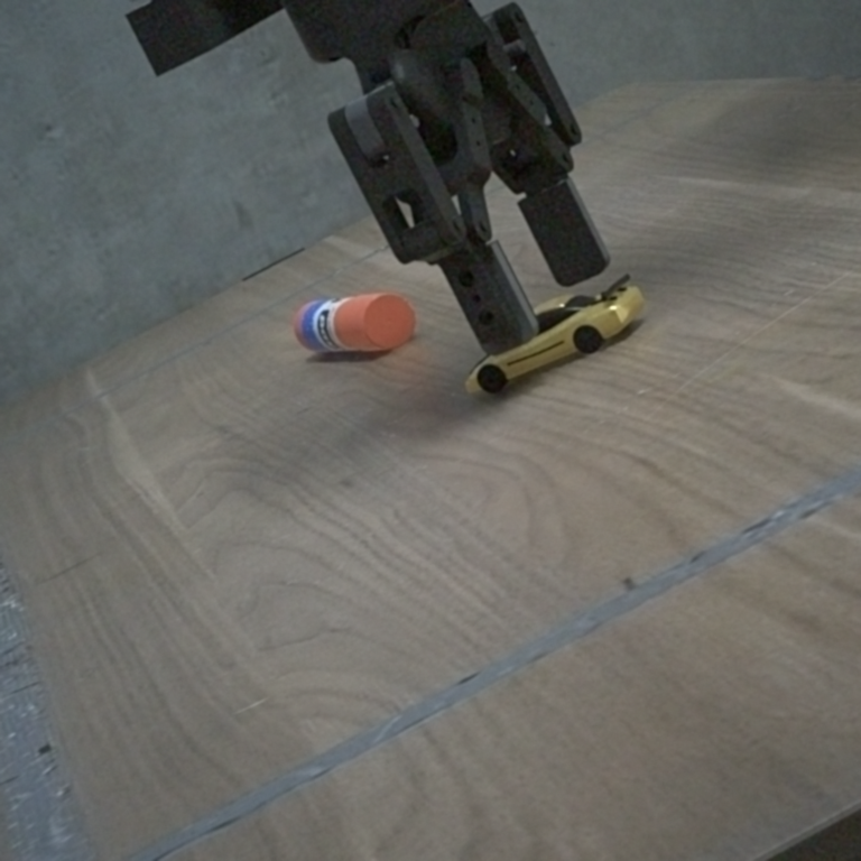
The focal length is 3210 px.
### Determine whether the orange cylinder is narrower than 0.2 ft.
Yes.

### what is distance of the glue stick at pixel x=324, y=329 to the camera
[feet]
4.8

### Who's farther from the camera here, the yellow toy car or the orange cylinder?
orange cylinder

